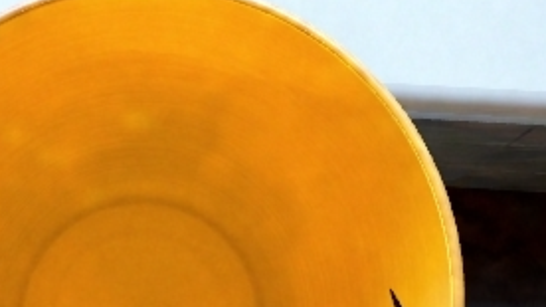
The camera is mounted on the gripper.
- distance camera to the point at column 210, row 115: 20 cm
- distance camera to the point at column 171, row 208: 24 cm
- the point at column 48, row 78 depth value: 18 cm
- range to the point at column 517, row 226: 57 cm
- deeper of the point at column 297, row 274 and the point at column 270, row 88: the point at column 297, row 274
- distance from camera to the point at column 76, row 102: 20 cm
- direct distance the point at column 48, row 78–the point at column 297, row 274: 7 cm
